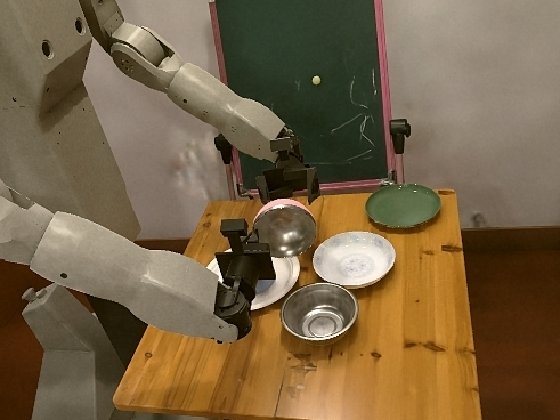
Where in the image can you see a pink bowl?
[283, 228]

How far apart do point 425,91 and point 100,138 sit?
1.142 metres

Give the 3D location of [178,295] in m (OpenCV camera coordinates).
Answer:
(-0.152, 0.127, 0.783)

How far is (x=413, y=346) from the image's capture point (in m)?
1.001

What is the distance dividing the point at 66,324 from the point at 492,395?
1.265 metres

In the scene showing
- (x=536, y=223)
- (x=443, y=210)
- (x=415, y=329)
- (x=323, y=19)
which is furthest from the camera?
(x=536, y=223)

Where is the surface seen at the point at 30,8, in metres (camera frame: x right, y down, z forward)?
(-0.408, -0.329, 0.845)

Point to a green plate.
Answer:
(402, 212)

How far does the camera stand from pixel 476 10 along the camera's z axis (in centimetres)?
164.4

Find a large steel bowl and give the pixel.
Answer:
(303, 312)

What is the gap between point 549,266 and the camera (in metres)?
2.033

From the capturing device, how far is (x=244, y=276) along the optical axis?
907 mm

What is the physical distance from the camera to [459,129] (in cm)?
188.1

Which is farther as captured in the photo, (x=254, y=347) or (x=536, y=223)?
(x=536, y=223)

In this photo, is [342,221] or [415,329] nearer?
[415,329]

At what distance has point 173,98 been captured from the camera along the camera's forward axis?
48.72 inches

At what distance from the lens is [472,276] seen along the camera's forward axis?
205.8 cm

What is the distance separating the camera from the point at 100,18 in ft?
3.852

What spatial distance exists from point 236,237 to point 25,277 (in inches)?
75.78

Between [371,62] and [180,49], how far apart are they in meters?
0.698
